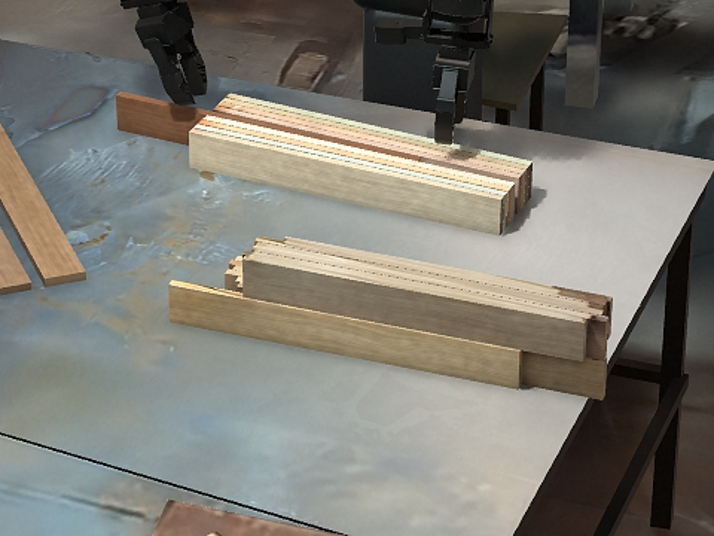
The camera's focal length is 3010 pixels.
Is the spot at (317, 256) set back farther from the camera than the spot at (478, 104)? Write 1 for yes and 0 for no. 0
What distance is there between the spot at (478, 104) and the spot at (542, 146), in cm? Digits only. 25
Next: the spot at (653, 157) or the spot at (429, 457), which is closer to the camera? spot at (429, 457)
What's the depth of the spot at (542, 146) in this frame, in cm? Digits only. 477
Find the depth of the spot at (384, 27). In cm, please. Digits only. 455
